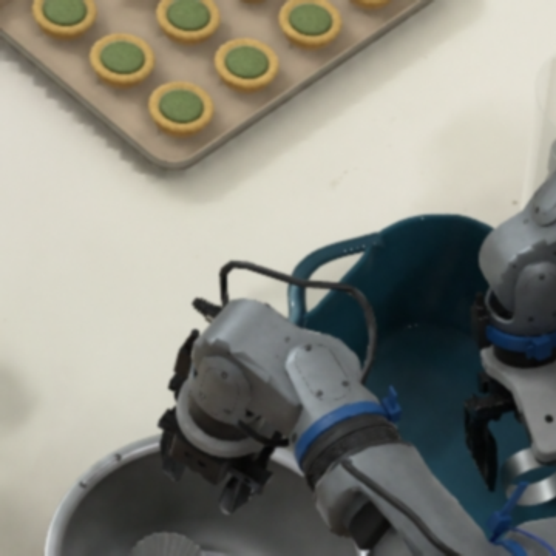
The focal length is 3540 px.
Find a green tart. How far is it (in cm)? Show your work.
Position in the image: (308, 23)
Opposite edges: (279, 25), (342, 25)
Size in pixels = 342 - 279 = 63 px
Physical size ≈ 4.9 cm
Depth = focal length × physical size / size in pixels = 3540 × 4.9 / 63 = 275.3 cm
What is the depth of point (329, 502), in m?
2.056
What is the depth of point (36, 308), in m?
2.550
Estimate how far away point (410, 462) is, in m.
2.065
